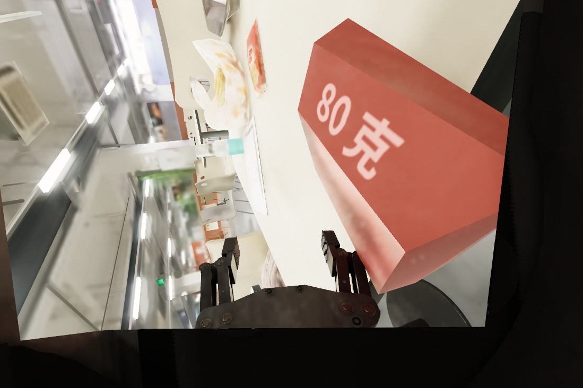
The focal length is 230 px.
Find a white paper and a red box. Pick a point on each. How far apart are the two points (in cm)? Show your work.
White paper: at (252, 162), depth ≈ 46.6 cm
Red box: at (368, 125), depth ≈ 8.7 cm
Difference across the image ≈ 9.9 cm
Depth difference = 46.6 - 8.7 = 37.9 cm
Straight-line distance = √(difference across the image² + depth difference²) = √(9.9² + 37.9²) = 39.2 cm
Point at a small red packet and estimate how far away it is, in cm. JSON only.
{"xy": [253, 44], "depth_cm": 31.7}
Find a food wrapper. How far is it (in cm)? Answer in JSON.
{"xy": [227, 118], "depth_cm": 42.5}
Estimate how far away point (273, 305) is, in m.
0.120
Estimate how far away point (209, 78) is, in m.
0.795
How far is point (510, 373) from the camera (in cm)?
1.2
